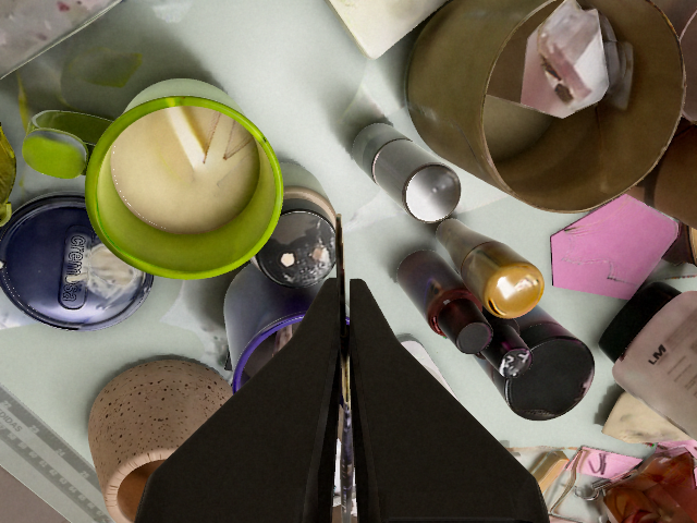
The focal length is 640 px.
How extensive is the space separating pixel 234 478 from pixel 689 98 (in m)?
0.403

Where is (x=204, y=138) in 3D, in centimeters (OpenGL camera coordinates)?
(-7.5, 6.3, -33.1)

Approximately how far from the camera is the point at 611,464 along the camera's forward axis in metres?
0.570

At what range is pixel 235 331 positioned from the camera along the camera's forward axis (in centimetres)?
36.3

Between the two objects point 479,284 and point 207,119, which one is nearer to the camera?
point 207,119

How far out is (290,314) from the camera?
335 mm

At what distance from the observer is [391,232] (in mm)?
428

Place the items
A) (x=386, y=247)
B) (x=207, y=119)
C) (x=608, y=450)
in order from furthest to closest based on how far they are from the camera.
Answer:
(x=608, y=450), (x=386, y=247), (x=207, y=119)

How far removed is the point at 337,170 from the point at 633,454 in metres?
0.392

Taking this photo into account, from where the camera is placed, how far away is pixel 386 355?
0.106 meters

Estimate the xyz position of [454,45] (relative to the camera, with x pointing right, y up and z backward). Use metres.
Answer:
(0.055, 0.111, -0.328)

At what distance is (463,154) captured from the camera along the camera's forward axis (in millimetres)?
339

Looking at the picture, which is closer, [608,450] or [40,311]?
[40,311]

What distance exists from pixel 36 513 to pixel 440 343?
1284 millimetres

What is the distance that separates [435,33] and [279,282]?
0.164 m

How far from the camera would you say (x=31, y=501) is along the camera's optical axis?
1379 mm

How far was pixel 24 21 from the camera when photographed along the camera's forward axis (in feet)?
0.972

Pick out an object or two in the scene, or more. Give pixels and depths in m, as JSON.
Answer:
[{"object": "flat tan cutout", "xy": [555, 461], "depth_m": 0.539}, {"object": "lime green mug", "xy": [168, 184], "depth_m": 0.336}]
